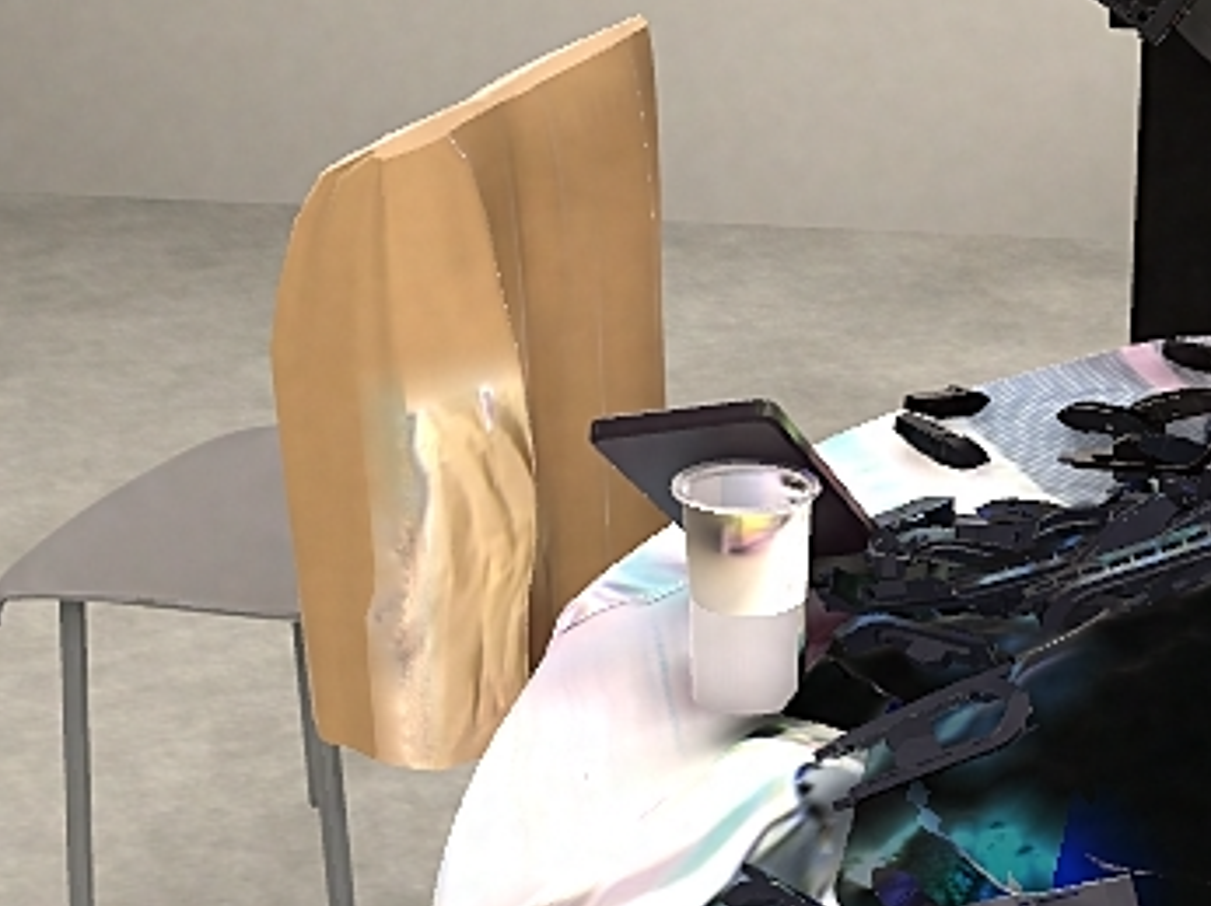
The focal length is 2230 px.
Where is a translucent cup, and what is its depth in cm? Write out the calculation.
Position in the image: (768, 501)
Opposite edges: (745, 458), (745, 713)
Apparent size = 713 - 458 = 255 px
Real size: about 9.7 cm
Distance = focal length * real size / apparent size = 2230 * 9.7 / 255 = 84.8 cm
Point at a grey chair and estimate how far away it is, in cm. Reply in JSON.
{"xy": [232, 536], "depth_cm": 201.3}
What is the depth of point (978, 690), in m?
0.78
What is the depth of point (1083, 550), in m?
0.82
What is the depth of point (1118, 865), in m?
0.71
